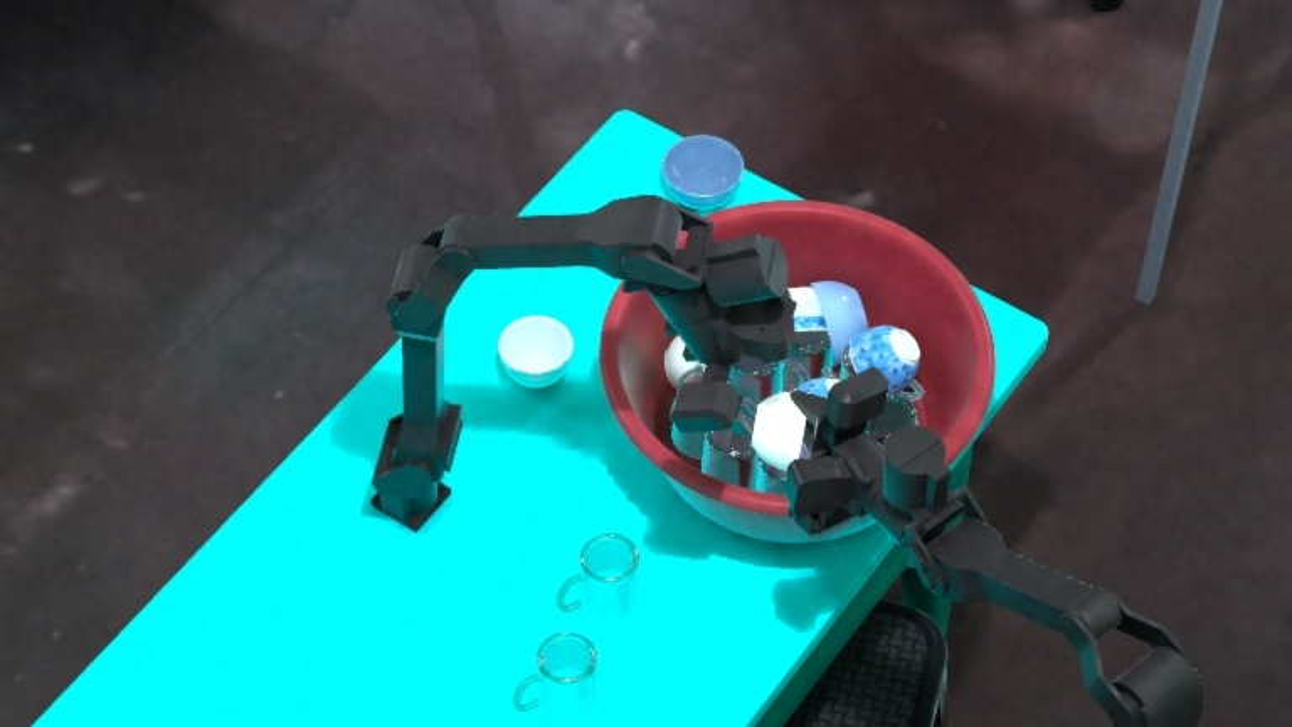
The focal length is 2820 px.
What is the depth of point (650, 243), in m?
2.596
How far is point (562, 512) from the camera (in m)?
3.046
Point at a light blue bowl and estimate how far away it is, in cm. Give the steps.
Position in the image: (697, 165)
Edges: (662, 171), (743, 171)
Apparent size = 743 - 662 = 81 px
True size ~ 9.4 cm
Distance from the camera = focal length * true size / apparent size = 2820 * 9.4 / 81 = 327.3 cm
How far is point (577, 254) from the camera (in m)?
2.642
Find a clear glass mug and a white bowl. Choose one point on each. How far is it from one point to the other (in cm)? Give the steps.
Clear glass mug: at (574, 697), depth ~ 285.3 cm
White bowl: at (778, 450), depth ~ 278.9 cm
Offset in the image plane ~ 32.4 cm
Depth offset = 285.3 - 278.9 = 6.4 cm
Total distance = sqrt(offset in the image plane**2 + depth offset**2) = sqrt(32.4**2 + 6.4**2) = 33.0 cm
